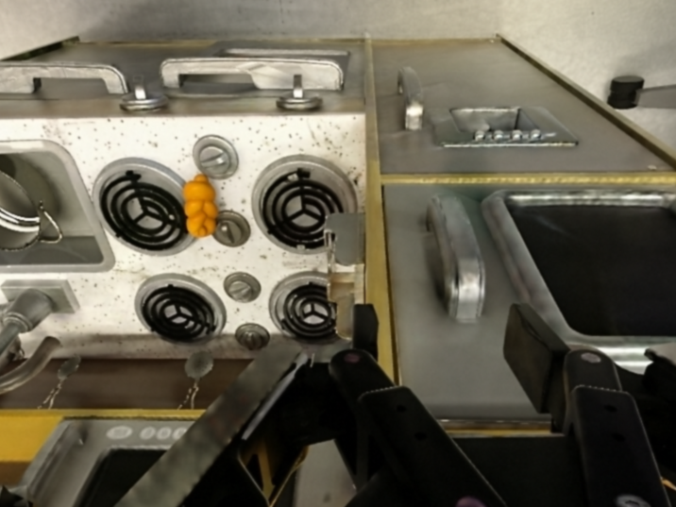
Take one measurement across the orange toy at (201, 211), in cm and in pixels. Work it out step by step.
Physical span ≈ 7.6 cm
Edge pixels: (197, 174), (204, 236)
Span in pixels = √((204 - 197)² + (236 - 174)²) = 62 px
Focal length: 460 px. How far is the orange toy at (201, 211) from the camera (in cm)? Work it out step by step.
Distance = focal length · physical span / span in pixels = 460 · 7.6 / 62 = 56.4 cm
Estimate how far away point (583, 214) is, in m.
0.323
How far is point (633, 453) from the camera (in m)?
0.082
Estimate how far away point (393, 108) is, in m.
0.558
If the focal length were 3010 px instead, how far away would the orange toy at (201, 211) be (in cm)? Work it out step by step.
Distance = focal length · physical span / span in pixels = 3010 · 7.6 / 62 = 369.0 cm
